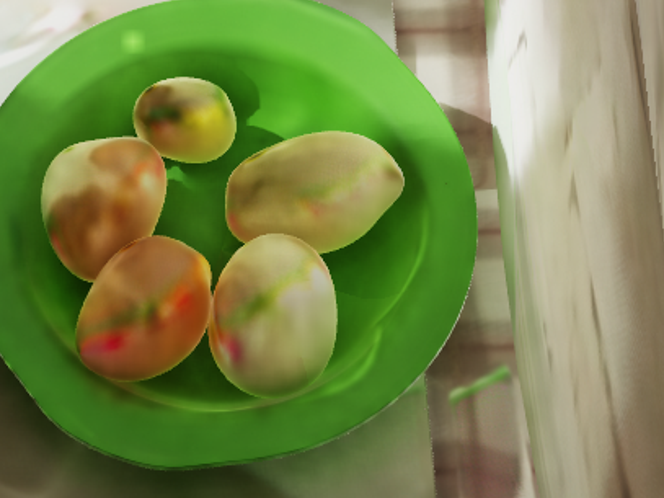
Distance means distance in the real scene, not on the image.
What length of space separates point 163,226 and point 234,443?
115 millimetres

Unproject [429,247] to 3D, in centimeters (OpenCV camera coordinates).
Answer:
(3.9, -0.1, 85.1)

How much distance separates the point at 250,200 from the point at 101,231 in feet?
0.199

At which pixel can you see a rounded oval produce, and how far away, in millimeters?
(90, 214), 834 millimeters

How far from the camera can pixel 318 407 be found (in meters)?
0.819

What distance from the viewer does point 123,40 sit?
2.900ft

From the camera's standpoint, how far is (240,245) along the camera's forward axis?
2.884 ft

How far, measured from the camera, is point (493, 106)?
0.914 metres

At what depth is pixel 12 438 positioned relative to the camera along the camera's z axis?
84.2 centimetres

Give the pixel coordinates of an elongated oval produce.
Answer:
(338, 177)

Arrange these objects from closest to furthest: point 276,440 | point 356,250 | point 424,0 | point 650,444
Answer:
point 650,444, point 276,440, point 356,250, point 424,0

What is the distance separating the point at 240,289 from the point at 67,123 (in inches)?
4.52

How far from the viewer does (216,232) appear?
0.881 metres

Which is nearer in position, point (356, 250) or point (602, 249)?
point (602, 249)

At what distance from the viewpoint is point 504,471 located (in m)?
0.851

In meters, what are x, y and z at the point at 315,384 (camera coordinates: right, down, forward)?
(-0.006, 0.053, 0.834)

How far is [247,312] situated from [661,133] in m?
0.328

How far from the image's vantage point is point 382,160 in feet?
2.796

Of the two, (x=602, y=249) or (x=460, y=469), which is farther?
(x=460, y=469)
